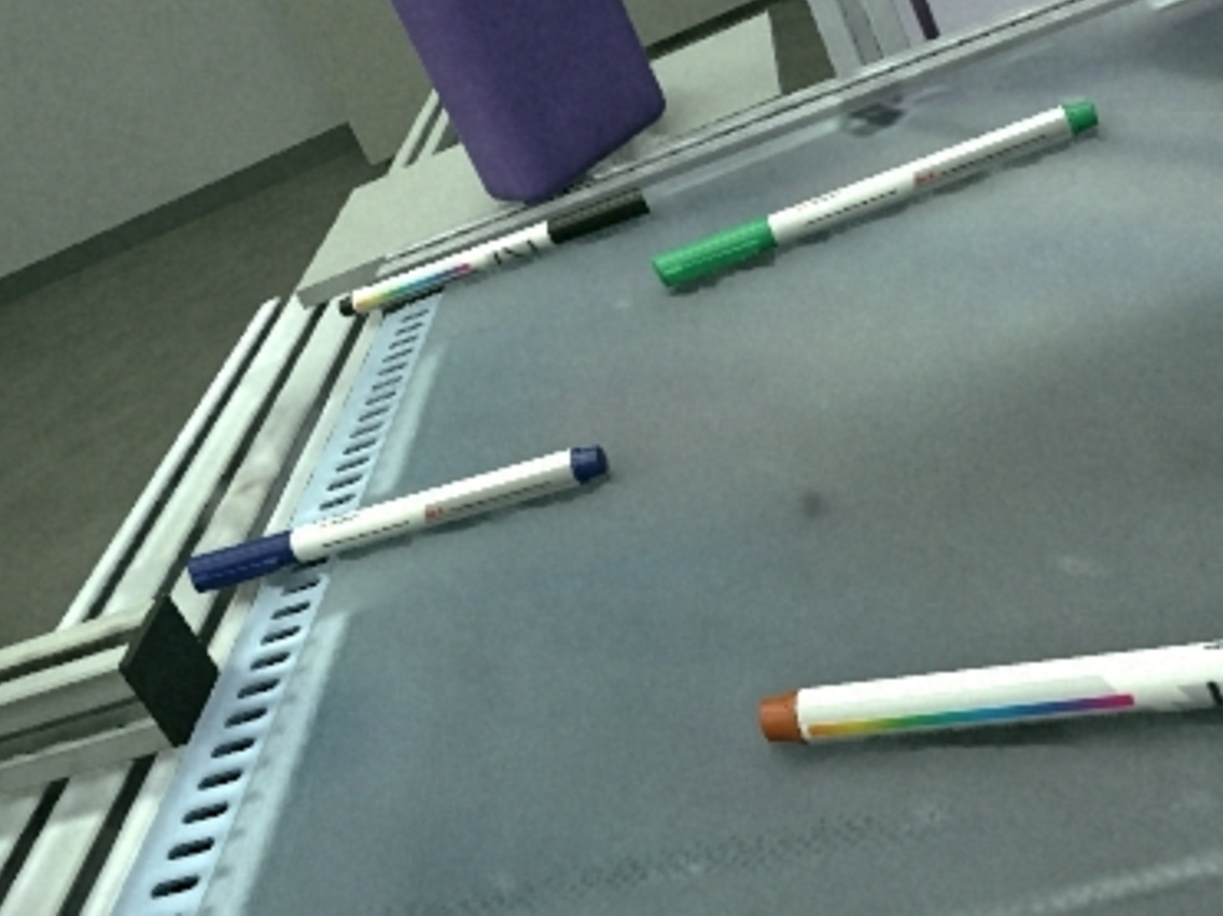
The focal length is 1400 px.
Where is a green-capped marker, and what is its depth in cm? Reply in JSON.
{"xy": [951, 169], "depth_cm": 43.4}
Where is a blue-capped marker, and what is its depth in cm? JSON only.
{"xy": [324, 532], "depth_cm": 41.5}
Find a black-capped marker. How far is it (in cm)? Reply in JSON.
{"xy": [499, 248], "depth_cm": 55.9}
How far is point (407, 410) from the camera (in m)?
0.488
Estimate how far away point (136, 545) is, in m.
0.523
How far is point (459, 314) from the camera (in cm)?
54.4
